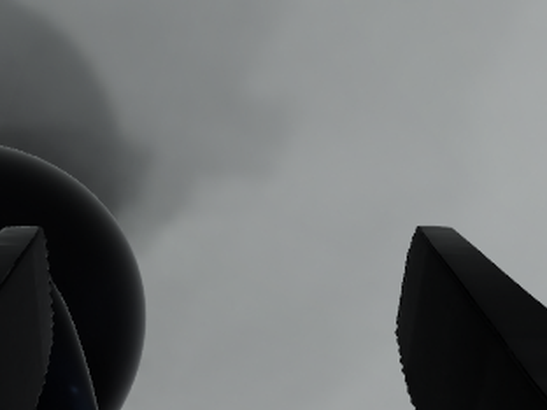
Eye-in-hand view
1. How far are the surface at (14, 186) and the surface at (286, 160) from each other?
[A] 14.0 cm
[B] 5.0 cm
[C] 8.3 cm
A
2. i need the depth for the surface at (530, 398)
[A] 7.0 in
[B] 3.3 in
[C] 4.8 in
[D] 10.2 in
B
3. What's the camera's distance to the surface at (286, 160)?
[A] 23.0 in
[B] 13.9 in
B
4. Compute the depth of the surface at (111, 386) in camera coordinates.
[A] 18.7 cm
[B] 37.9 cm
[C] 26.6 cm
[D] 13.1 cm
C
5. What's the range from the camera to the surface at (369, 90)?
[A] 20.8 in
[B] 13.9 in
B
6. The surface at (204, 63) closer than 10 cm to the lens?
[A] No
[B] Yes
A
